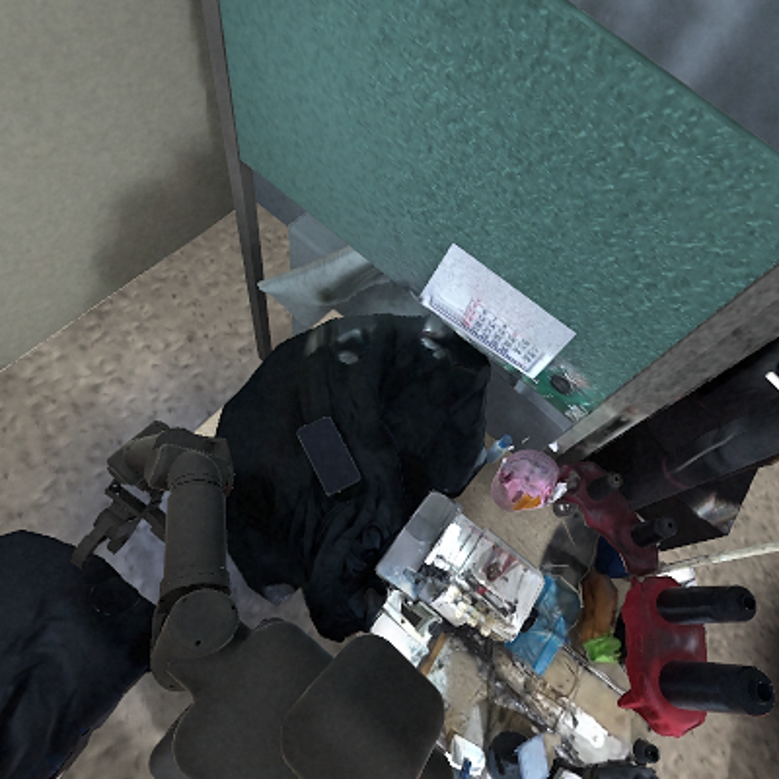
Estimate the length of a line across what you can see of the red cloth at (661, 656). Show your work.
Actual size ≈ 15.6 cm
Edge pixels: (627, 656), (706, 656)
Apparent size = 706 - 627 = 79 px
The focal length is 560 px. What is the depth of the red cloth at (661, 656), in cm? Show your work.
Distance from the camera = focal length · actual size / apparent size = 560 · 15.6 / 79 = 110.6 cm
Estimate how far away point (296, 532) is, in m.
1.12
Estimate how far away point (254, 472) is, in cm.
115.8
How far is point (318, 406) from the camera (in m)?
1.21
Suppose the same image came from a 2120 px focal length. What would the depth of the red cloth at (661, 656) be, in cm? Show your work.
Distance from the camera = focal length · actual size / apparent size = 2120 · 15.6 / 79 = 418.6 cm
